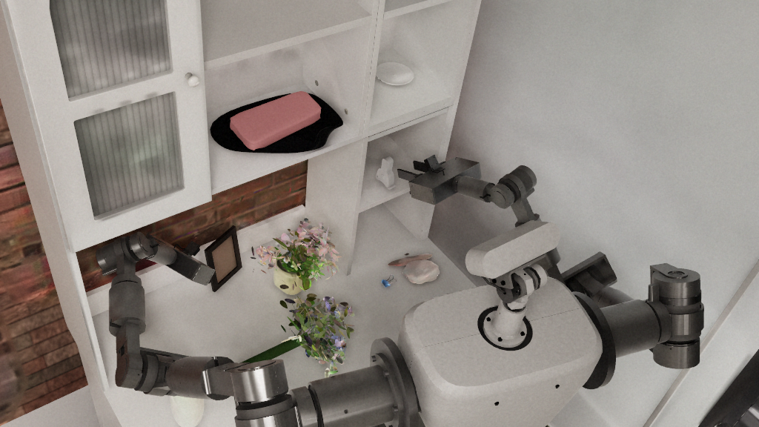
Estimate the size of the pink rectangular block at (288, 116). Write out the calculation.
True size ~ 21.2 cm
Edge pixels: (237, 135), (319, 105)
Apparent size = sqrt((319 - 237)**2 + (135 - 105)**2) = 87 px
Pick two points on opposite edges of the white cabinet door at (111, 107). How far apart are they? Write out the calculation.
True size ~ 29.7 cm
Edge pixels: (37, 127), (205, 83)
Apparent size = sqrt((205 - 37)**2 + (127 - 83)**2) = 174 px
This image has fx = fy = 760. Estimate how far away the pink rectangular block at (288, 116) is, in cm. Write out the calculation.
Depth = focal length * true size / apparent size = 760 * 21.2 / 87 = 185.2 cm
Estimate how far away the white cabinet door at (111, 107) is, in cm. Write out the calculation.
Depth = focal length * true size / apparent size = 760 * 29.7 / 174 = 129.7 cm
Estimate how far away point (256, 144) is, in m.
1.690
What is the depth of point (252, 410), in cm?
115.3
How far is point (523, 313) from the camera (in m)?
1.199
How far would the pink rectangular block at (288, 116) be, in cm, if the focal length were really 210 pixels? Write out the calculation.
Depth = focal length * true size / apparent size = 210 * 21.2 / 87 = 51.2 cm
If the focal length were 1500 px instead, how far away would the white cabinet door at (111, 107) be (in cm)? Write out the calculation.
Depth = focal length * true size / apparent size = 1500 * 29.7 / 174 = 256.0 cm
